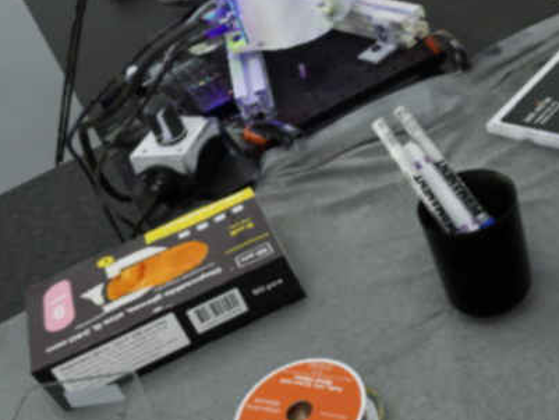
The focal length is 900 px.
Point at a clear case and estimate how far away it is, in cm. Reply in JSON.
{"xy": [81, 416], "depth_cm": 74.3}
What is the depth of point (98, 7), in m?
1.57
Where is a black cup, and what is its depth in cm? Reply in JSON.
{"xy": [502, 261], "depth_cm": 72.0}
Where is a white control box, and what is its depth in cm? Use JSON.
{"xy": [162, 168], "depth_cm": 102.6}
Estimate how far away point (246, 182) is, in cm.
102.6
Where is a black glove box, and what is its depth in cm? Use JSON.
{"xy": [248, 270], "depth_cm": 80.6}
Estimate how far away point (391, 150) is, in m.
0.73
